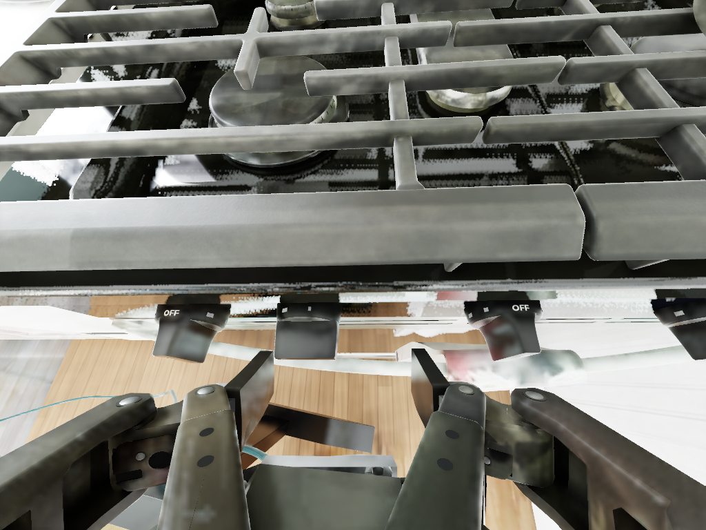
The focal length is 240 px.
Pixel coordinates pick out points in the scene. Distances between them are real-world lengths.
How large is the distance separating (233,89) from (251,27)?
4.6 cm

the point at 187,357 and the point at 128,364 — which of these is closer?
the point at 187,357

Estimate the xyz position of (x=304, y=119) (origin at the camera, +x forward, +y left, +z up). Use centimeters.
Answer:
(19.1, 3.8, 11.5)

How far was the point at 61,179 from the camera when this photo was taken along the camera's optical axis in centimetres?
18.0

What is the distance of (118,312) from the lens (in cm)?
22.6

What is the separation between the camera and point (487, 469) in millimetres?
70

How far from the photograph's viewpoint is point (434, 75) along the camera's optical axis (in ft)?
0.497

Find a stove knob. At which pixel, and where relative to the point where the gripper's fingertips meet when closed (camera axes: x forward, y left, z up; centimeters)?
(186, 328), offset (5.2, 11.9, 0.7)

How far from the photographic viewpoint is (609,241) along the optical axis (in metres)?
0.103

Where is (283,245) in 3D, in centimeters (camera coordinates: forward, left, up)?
(11.0, 3.2, 0.9)

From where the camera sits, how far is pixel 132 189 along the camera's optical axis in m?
0.202

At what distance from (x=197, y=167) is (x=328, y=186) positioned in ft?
0.391

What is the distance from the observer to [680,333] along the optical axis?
19.5 centimetres

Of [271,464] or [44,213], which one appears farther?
[44,213]

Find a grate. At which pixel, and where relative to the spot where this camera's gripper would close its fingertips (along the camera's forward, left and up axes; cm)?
(679,207), offset (-2.7, -14.4, 7.9)

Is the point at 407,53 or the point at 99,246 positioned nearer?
the point at 99,246

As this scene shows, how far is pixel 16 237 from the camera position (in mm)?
115

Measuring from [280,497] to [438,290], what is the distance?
114 mm

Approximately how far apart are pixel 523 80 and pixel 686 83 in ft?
0.487
